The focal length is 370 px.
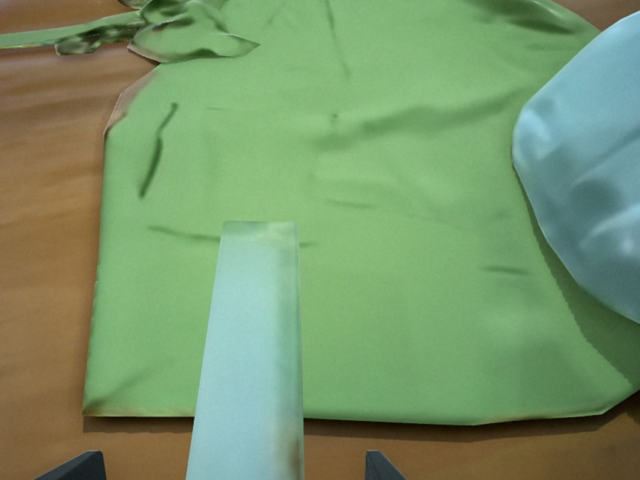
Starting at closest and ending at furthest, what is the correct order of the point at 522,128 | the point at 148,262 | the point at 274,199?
1. the point at 148,262
2. the point at 274,199
3. the point at 522,128

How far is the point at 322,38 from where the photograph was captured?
0.909 ft

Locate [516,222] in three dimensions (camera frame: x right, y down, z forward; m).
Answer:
(0.094, -0.008, 0.180)

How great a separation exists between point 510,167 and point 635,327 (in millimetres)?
93

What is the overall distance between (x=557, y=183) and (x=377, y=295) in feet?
0.319

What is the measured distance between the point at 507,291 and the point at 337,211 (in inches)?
3.27

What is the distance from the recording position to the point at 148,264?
0.160 m

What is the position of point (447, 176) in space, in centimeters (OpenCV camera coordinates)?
(6.7, -3.3, 19.7)

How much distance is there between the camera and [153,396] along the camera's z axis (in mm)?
128

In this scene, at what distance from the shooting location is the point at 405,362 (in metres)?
0.139

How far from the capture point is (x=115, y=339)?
0.457 ft

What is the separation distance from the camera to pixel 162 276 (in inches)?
6.15

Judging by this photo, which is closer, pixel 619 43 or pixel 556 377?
pixel 556 377

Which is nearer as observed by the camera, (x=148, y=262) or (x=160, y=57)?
(x=148, y=262)

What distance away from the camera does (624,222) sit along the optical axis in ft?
0.461

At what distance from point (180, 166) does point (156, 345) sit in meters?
0.099

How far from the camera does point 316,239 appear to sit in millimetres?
171
